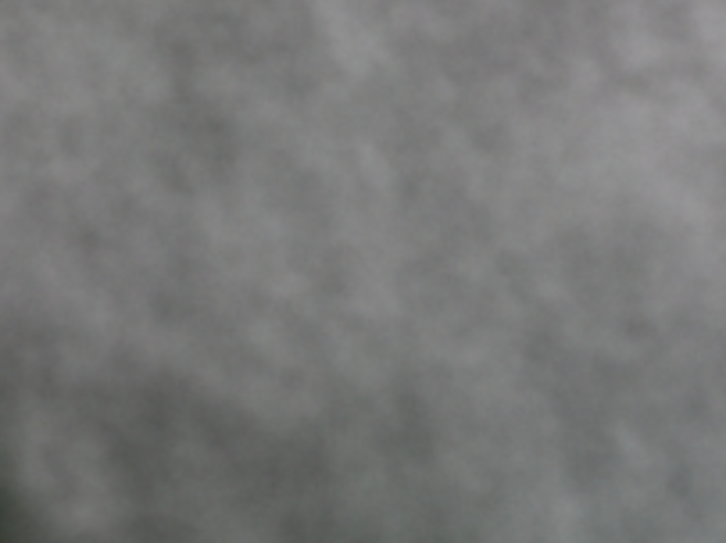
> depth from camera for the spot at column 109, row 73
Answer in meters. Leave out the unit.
1.262
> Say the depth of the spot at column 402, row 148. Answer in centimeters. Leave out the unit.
124.2
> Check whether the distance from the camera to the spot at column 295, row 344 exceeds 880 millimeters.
yes
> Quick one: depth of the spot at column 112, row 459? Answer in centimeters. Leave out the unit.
114.1
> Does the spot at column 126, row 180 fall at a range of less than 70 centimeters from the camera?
no
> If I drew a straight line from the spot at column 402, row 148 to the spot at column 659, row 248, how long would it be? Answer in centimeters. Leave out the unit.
14.4
